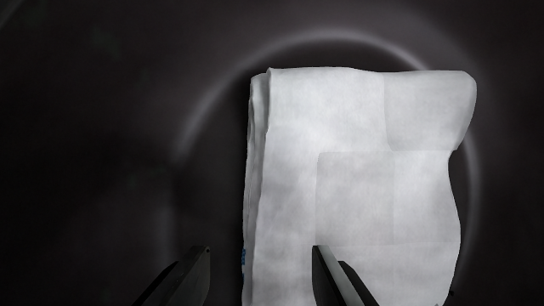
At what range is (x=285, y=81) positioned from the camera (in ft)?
0.254

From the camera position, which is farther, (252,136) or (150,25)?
(252,136)

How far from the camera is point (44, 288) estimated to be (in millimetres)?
55

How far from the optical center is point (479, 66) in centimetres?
12.3

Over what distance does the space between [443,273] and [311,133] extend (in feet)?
0.357

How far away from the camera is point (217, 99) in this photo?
0.098 meters

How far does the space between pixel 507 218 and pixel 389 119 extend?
0.151 m

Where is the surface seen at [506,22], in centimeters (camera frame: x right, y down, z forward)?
(14.3, -8.0, 10.3)

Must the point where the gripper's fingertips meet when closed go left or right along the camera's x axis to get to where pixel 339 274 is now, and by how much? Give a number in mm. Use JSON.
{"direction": "right", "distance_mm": 27}

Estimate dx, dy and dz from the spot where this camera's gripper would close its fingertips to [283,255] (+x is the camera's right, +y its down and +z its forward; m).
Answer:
(0.011, 0.003, 0.009)

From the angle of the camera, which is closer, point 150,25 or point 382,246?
point 150,25

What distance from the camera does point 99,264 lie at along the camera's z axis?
0.231 ft

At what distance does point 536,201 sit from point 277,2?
23.3 centimetres

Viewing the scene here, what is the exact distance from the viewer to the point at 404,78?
9.2 cm

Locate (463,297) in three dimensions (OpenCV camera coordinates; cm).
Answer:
(15.7, 11.8, 13.9)

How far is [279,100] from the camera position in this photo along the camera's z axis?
0.243 ft

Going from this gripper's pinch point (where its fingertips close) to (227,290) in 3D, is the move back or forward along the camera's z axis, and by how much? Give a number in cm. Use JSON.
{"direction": "forward", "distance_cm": 2.0}

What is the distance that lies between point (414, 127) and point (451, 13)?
0.085 metres

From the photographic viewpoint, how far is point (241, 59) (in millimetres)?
98

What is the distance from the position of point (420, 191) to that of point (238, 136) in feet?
0.352

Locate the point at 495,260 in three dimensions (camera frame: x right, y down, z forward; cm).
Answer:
(18.2, 8.7, 13.8)

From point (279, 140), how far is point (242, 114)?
0.036 meters

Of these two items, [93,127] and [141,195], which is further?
[141,195]

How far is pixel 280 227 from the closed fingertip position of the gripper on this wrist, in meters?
0.018

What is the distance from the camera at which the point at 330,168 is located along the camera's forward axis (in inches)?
3.49
